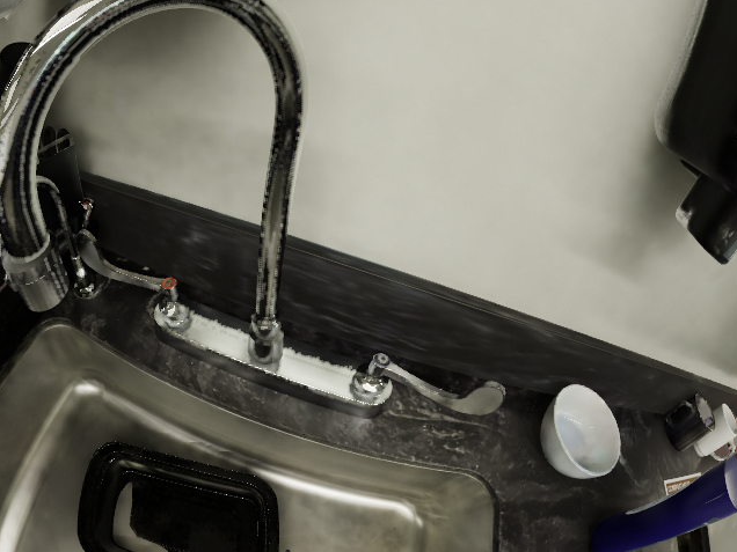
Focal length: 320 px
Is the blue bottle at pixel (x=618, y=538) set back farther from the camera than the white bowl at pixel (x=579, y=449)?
No.
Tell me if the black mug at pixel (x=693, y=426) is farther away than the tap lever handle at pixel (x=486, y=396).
Yes.
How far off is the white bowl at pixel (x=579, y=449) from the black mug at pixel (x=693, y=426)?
Roughly 292 mm.
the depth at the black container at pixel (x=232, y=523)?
Roughly 271 mm.
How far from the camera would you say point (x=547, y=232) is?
Roughly 242 mm.
